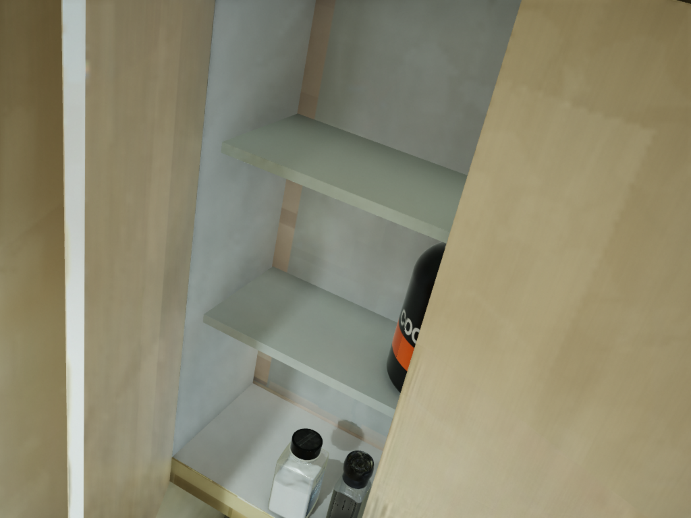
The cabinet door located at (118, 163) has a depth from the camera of 25.1 in.
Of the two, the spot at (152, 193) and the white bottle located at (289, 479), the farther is the white bottle located at (289, 479).
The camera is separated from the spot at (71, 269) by 24.0 in.
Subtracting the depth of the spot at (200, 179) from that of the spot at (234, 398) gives 17.6 in.
